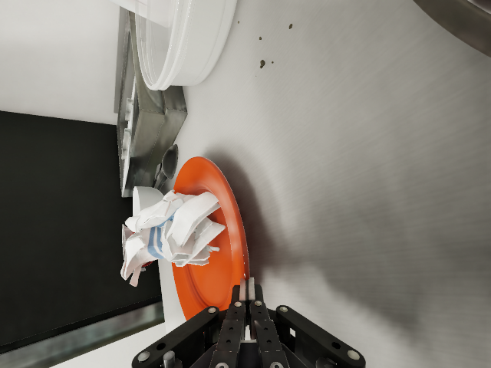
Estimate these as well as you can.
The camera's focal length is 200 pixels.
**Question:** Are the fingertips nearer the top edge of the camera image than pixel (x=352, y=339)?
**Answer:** yes

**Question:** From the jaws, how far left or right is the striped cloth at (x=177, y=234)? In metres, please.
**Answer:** 0.083 m left

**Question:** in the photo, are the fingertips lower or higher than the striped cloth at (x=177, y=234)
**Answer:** lower

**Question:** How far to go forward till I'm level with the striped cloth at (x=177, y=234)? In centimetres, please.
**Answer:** 5.0 cm

